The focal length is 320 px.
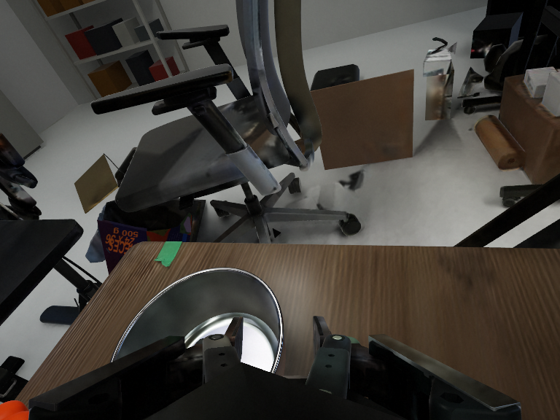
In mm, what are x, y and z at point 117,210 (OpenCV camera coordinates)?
(-535, 1, 1037)

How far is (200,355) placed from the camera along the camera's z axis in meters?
0.134

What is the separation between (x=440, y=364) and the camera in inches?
4.42

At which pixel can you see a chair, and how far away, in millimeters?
[220, 149], 918 millimeters

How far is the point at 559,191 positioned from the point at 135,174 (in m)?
0.964

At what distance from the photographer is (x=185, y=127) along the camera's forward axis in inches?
43.91

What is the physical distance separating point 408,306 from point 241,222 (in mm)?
999

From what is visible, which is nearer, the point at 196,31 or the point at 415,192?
the point at 196,31

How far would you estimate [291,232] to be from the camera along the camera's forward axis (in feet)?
4.405

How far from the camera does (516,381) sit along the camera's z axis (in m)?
0.181

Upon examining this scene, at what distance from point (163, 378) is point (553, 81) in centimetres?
143.3

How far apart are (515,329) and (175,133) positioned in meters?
1.089

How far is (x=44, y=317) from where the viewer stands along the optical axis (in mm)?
1308

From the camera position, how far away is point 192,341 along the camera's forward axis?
256 mm

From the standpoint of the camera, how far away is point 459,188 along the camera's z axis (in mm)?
1279

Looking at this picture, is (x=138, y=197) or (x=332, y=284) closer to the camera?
(x=332, y=284)

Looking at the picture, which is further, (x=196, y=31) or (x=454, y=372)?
(x=196, y=31)

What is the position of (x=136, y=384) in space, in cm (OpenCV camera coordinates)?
(-5.1, 6.2, 11.1)
